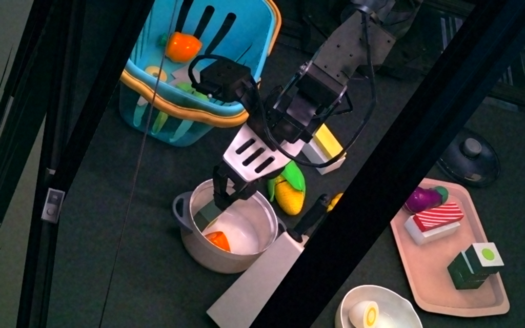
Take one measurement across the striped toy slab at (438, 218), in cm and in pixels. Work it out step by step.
True span ≈ 2.7 cm
Edges: (435, 207), (441, 226)
Span in the image = √((441 - 435)² + (226 - 207)²) = 20 px
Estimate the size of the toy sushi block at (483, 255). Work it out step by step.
True span ≈ 4.5 cm
Edges: (477, 242), (491, 274)
Span in the image = √((491 - 477)² + (274 - 242)²) = 35 px
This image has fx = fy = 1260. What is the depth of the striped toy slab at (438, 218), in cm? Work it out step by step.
Distance from the camera = focal length × true span / span in the image = 1260 × 2.7 / 20 = 170.1 cm
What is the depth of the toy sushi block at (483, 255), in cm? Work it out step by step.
Distance from the camera = focal length × true span / span in the image = 1260 × 4.5 / 35 = 162.0 cm
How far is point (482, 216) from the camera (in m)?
1.806
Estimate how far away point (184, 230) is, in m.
1.544
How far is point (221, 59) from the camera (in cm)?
146.5
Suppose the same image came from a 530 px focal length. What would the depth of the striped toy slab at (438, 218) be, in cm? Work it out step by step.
Distance from the camera = focal length × true span / span in the image = 530 × 2.7 / 20 = 71.5 cm
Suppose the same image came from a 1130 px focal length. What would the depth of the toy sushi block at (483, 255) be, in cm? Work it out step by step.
Distance from the camera = focal length × true span / span in the image = 1130 × 4.5 / 35 = 145.3 cm
